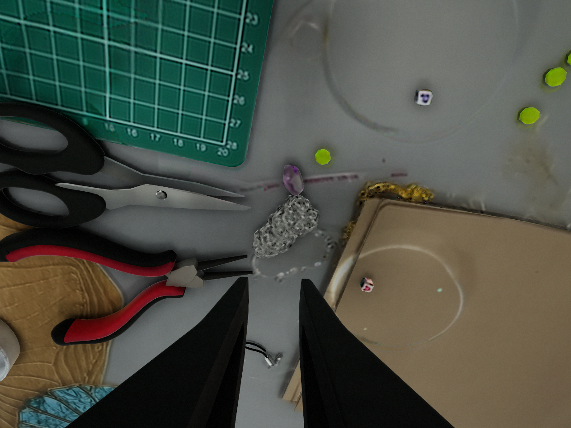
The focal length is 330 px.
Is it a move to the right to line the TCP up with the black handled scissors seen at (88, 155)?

nope

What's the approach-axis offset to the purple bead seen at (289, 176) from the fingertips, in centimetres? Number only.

5.3

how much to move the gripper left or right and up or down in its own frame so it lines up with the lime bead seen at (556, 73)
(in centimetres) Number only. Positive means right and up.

[+11.1, +6.4]

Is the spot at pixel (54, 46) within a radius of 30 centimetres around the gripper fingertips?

yep

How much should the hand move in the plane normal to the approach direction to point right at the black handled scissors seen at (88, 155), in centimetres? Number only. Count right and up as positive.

[-8.1, +3.1]

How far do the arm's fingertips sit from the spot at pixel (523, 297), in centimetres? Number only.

15.9

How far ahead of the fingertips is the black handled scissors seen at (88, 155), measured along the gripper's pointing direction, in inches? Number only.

2.0

